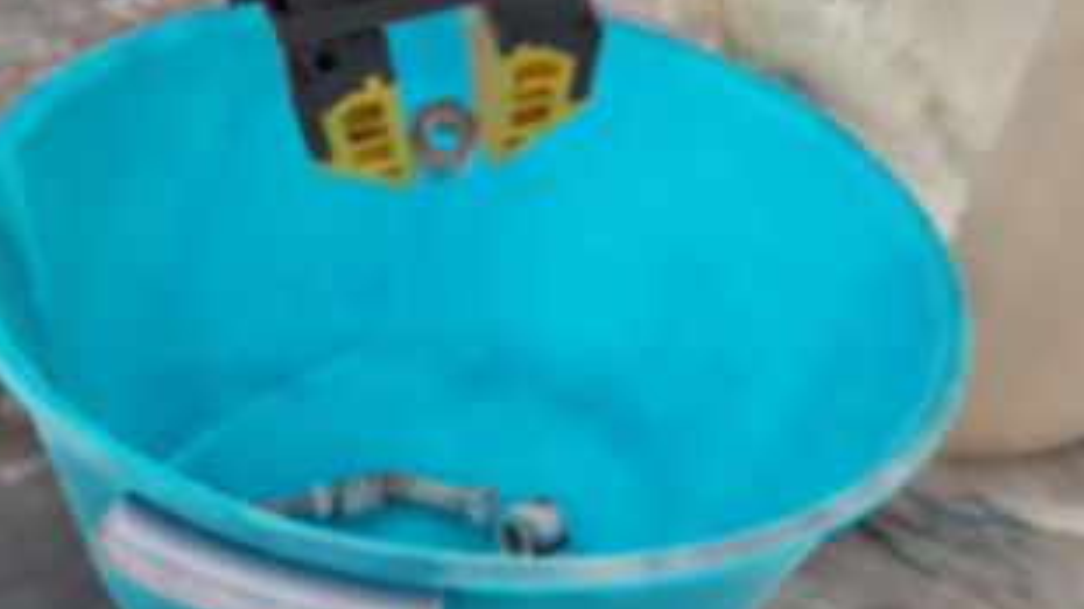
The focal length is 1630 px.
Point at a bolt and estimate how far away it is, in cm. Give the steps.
Pixel: (421, 488)
Opposite edges: (384, 469), (492, 509)
Size in pixels = sqrt((492 - 384)^2 + (509 - 469)^2) = 115 px
True size ≈ 4.1 cm
Depth = focal length * true size / size in pixels = 1630 * 4.1 / 115 = 58.1 cm
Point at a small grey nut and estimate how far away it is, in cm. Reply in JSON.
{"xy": [442, 159], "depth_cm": 43.8}
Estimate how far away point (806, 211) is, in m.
0.533
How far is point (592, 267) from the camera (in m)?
0.599
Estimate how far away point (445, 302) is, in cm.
62.1
